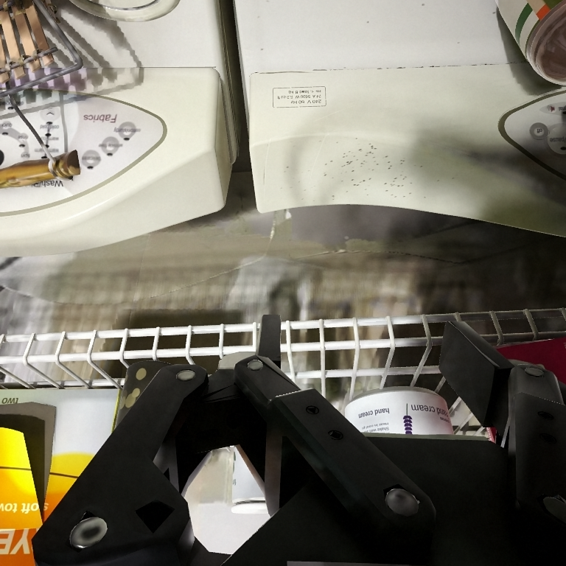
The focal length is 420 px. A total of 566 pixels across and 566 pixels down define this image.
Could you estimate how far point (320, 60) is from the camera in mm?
439

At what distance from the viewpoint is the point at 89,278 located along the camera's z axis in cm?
79.0

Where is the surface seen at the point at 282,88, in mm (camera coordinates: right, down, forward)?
(0, -207, 445)

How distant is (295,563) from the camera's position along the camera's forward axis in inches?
2.40

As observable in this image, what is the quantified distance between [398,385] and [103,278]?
55.8cm

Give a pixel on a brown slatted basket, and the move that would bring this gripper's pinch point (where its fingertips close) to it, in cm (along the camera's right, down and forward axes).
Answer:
(52, 166), offset (-25.6, -13.5, 24.2)

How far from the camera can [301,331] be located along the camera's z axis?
26.92 inches

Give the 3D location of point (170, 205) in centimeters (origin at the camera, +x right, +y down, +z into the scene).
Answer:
(-12.5, -8.6, 46.6)

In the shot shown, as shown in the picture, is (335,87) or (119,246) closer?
(335,87)

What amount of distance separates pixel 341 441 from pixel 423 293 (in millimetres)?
664

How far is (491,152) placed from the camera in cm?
42.3

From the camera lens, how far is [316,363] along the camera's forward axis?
2.131 ft

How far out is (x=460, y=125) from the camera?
429 millimetres

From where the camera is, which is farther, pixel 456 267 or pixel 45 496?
pixel 456 267

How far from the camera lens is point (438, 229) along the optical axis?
77.9 cm

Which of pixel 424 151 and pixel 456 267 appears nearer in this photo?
pixel 424 151

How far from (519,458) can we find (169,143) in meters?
0.42

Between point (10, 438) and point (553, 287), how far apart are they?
2.494 ft
